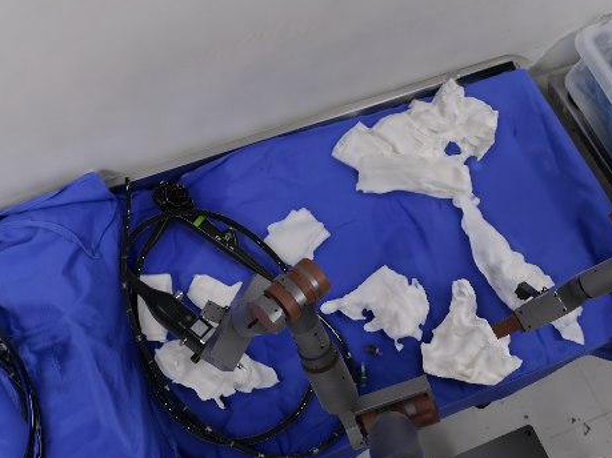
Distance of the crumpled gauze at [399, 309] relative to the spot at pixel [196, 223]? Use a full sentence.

A straight line from the spot at pixel [196, 223] to the crumpled gauze at [399, 309] would be 0.41 metres long.

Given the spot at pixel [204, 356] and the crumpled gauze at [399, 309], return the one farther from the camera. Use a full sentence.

Ranking the spot at pixel [204, 356] and the crumpled gauze at [399, 309] by depth, the farther comes out as the crumpled gauze at [399, 309].

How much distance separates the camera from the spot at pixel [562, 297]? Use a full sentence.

The camera is separated from the spot at pixel [562, 297] by 1.33 metres.

